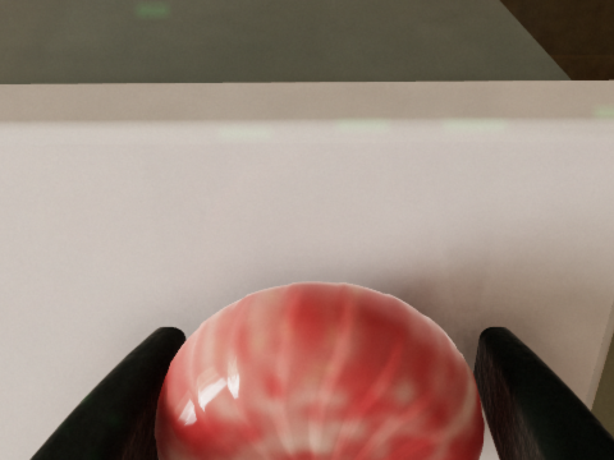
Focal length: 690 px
- Along the viewing direction, how far away is the spot at (388,28)?
[1] 101.7 cm
[2] 56.2 cm
[3] 17.2 cm
[4] 31.1 cm
- 3
- What depth does the camera see the spot at (484,78) at?
[1] 14.1 cm
[2] 8.5 cm
- 1
- Depth of the spot at (200,206) from the viewer?
[1] 11.6 cm
[2] 25.2 cm
[3] 5.4 cm
[4] 54.5 cm
- 1
- Which lies at a shorter distance from the camera: the spot at (264,18) or the spot at (196,262)?
[1] the spot at (196,262)
[2] the spot at (264,18)
- 1
- Work out how far the spot at (488,228) is from the camera's viewpoint.
[1] 11.8 cm
[2] 7.5 cm
[3] 18.4 cm
- 1
